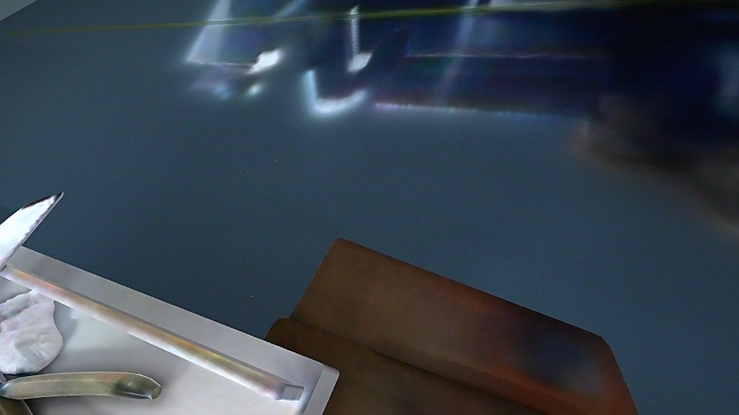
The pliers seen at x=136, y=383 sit 20.7 cm from the camera.
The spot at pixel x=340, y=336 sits 32.0 cm from the camera.
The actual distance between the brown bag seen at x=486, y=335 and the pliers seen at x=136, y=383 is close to 28.8 cm.
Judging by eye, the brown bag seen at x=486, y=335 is 29.7 cm from the camera.
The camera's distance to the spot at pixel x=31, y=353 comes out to 24.0 cm.
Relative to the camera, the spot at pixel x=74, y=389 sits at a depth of 21.2 cm.
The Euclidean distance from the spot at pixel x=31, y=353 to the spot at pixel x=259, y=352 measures 19.0 cm.
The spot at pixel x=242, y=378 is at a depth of 18.2 cm.
